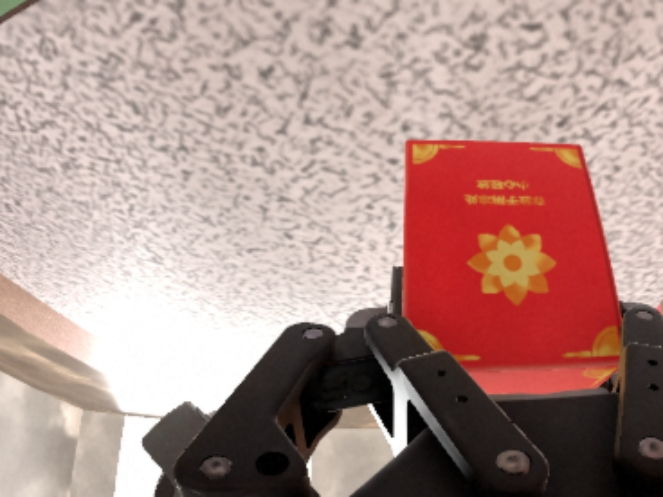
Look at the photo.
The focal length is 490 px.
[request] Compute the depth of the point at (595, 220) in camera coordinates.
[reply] Around 0.134 m.
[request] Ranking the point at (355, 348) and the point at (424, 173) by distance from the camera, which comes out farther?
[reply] My answer is the point at (424, 173).
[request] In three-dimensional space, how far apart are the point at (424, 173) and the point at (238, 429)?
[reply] About 0.099 m.
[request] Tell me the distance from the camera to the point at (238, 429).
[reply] About 0.086 m from the camera.
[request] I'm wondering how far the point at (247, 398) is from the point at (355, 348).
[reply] It's about 0.036 m.
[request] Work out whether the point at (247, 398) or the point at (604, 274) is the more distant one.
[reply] The more distant is the point at (604, 274).
